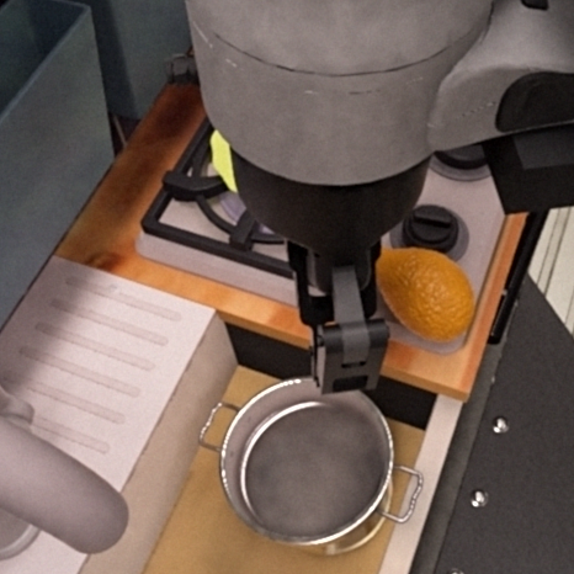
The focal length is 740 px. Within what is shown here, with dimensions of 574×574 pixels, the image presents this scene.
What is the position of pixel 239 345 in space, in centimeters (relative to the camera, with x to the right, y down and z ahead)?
(-3.5, 4.3, 53.7)

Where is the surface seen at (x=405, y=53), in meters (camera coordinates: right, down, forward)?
(0.029, -0.058, 0.184)

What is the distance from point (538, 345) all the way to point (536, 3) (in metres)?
0.755

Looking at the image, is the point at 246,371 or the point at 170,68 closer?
the point at 170,68

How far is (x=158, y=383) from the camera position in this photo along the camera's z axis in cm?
46.5

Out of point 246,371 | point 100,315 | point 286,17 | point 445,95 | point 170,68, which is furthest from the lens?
point 246,371

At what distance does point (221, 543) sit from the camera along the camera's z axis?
504mm

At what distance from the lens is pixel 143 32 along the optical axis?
47.1 cm

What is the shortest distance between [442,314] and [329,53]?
0.263 m

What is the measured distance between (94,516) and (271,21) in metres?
0.161

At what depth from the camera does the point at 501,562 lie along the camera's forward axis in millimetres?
783

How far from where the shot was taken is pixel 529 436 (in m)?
0.855

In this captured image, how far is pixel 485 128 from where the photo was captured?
8.93 inches

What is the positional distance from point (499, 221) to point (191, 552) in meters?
0.311

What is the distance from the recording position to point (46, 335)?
0.489 metres

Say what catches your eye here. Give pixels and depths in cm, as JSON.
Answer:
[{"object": "orange brown chicken drumstick", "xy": [450, 308], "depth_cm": 42.2}, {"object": "silver metal pot", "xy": [299, 463], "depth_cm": 47.8}]

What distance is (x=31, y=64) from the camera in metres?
0.439

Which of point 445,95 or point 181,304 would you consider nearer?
point 445,95
